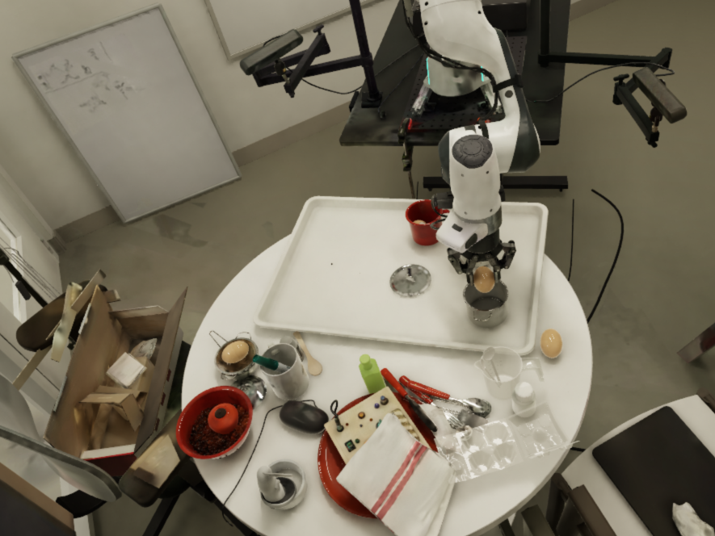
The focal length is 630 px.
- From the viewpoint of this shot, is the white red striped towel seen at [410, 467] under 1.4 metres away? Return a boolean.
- true
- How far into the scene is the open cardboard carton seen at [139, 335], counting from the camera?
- 1.88 metres
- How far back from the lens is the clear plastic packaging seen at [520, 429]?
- 1.19 metres
